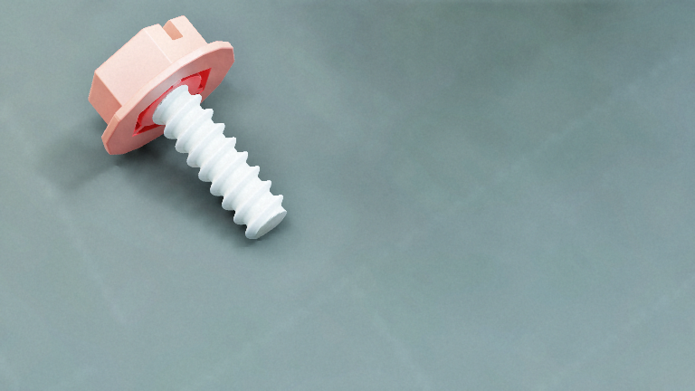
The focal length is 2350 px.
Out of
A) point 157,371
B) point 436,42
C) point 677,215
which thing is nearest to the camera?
point 157,371

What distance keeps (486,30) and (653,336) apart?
3.74 inches

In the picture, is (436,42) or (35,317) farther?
(436,42)

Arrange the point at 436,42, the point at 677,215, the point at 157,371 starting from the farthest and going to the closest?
the point at 436,42 > the point at 677,215 > the point at 157,371

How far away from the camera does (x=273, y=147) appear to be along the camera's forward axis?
0.52m

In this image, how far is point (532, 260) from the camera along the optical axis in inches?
19.43

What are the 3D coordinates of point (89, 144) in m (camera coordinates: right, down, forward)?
(-0.057, -0.011, 0.515)

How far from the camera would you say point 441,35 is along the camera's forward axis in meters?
0.54

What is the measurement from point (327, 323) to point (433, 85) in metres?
0.07

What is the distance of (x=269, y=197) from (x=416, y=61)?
0.06 metres

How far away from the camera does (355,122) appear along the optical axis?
1.706 feet

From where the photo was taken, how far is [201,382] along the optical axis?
1.544ft

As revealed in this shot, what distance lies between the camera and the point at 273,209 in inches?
19.27

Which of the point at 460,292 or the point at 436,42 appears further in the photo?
the point at 436,42

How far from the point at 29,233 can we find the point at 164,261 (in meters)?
0.03

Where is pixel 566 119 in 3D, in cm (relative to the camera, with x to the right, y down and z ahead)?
(4.8, -1.7, 52.2)

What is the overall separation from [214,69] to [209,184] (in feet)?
0.08

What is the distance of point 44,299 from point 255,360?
0.153 feet

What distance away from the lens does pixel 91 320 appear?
481 millimetres

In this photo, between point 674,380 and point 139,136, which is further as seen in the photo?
point 139,136

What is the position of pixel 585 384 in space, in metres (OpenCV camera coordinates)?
(0.048, 0.038, 0.472)

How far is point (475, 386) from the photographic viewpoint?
1.545ft

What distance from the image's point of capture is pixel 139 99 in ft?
1.59
